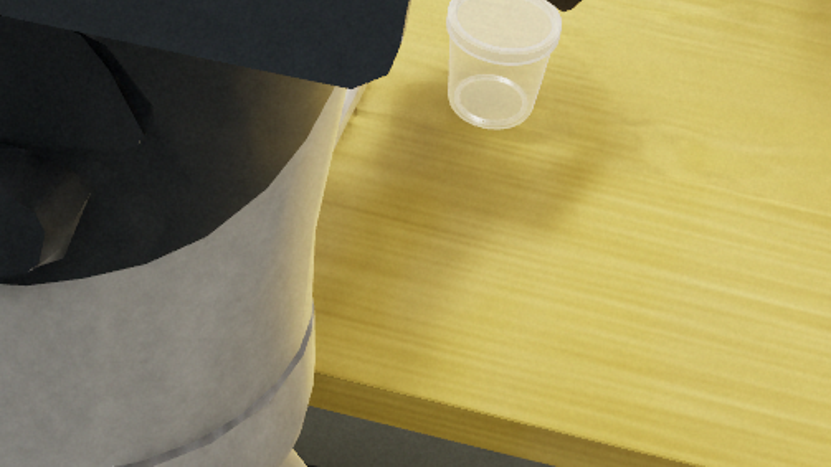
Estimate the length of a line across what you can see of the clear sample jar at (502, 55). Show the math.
Real span ≈ 5.1 cm
Edges: (449, 55), (550, 55)
Span in the image = 550 - 449 = 101 px
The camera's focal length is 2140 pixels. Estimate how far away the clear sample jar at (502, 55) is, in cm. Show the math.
Depth = focal length × real span / span in the image = 2140 × 5.1 / 101 = 108.1 cm
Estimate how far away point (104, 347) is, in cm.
63.7
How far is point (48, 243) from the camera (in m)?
0.594
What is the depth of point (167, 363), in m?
0.651
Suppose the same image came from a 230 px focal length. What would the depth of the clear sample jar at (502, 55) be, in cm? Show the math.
Depth = focal length × real span / span in the image = 230 × 5.1 / 101 = 11.6 cm
